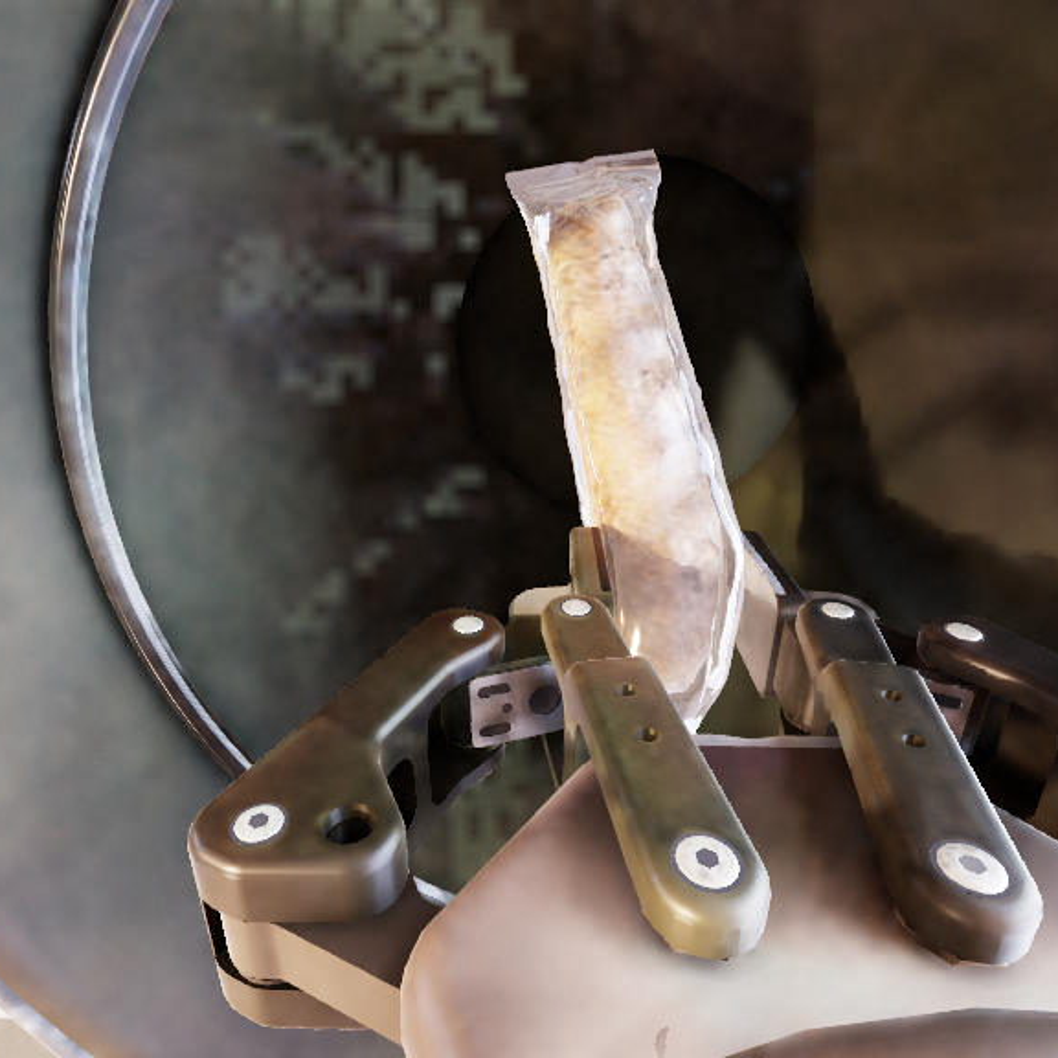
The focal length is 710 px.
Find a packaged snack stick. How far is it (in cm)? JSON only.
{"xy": [682, 610], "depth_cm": 15.0}
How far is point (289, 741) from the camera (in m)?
0.092
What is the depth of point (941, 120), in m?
0.186
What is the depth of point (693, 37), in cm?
20.4
